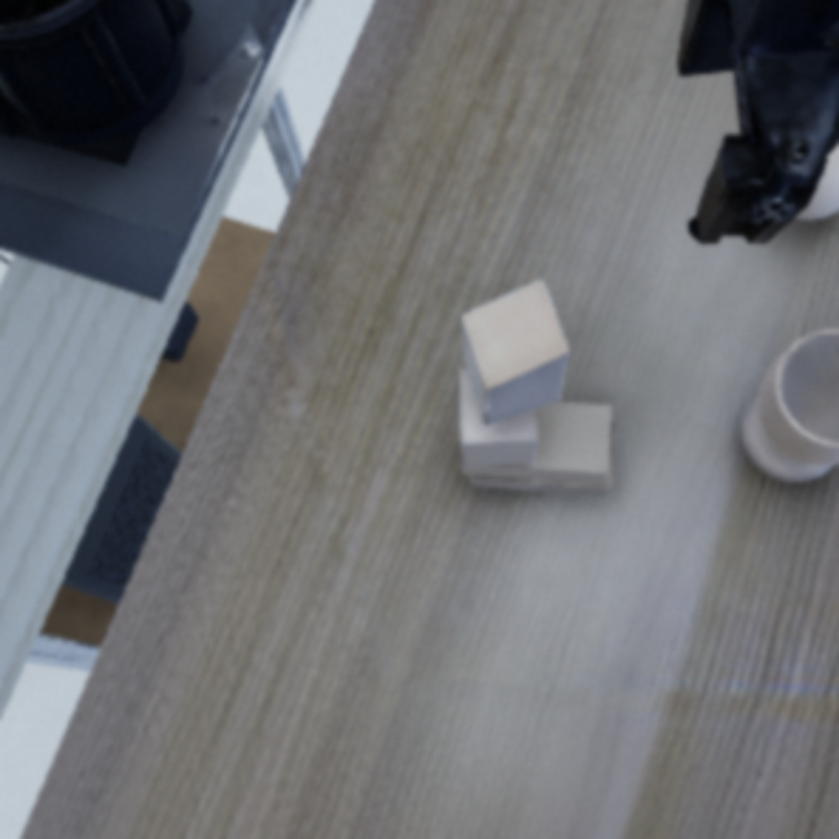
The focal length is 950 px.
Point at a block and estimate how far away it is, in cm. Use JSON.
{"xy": [505, 352], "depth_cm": 32.4}
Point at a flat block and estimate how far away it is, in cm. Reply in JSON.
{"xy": [579, 426], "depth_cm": 38.6}
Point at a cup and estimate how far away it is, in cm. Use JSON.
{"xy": [814, 406], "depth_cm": 38.7}
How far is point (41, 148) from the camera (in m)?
0.450
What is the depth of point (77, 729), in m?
0.404
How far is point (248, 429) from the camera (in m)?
0.427
